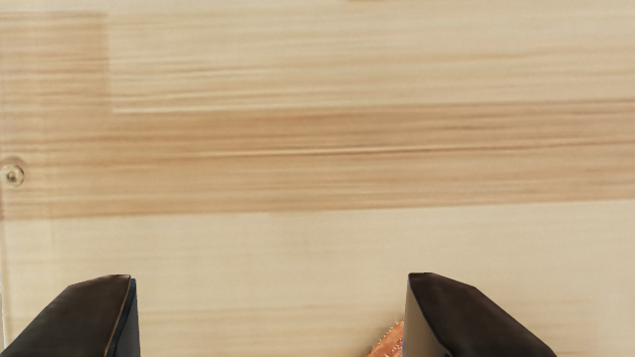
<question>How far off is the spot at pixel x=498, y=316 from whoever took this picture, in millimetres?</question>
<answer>145mm</answer>
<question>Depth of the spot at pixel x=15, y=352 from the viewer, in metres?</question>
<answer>0.128m</answer>
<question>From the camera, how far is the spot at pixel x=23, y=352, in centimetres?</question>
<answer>12.8cm</answer>
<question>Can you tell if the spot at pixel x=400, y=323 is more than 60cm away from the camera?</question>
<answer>no</answer>
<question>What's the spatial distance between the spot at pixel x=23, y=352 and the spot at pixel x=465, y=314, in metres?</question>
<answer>0.073m</answer>
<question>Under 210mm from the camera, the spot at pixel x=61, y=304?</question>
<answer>yes</answer>
